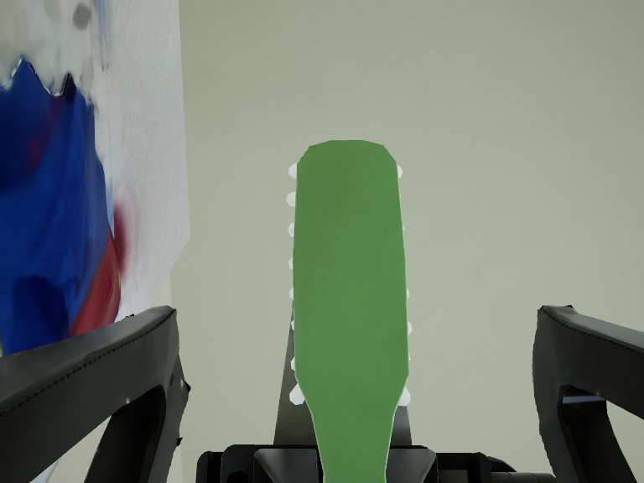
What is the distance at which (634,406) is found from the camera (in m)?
0.073

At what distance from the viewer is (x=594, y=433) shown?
0.091 m

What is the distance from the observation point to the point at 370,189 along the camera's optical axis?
0.499ft

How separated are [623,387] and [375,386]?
7.0 cm

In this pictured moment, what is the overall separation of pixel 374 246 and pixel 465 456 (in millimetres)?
116

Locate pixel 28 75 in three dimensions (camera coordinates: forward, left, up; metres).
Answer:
(0.314, 0.142, 0.080)

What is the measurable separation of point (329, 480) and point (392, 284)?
0.143 ft

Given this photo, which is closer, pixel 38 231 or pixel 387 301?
pixel 387 301

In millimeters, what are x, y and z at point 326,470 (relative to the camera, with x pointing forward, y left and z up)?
(135, -1, -48)

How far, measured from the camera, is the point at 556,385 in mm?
93

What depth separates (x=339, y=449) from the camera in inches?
5.36

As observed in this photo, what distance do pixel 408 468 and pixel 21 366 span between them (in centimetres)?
14.3

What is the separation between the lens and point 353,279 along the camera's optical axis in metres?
0.146

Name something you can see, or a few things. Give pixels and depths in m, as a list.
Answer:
- green brush [333, 261]: 0.147 m

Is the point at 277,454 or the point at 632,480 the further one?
the point at 277,454

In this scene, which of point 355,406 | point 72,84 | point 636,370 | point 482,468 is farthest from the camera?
point 72,84

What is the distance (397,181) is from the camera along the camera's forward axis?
0.153 metres

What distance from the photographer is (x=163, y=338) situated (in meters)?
0.093
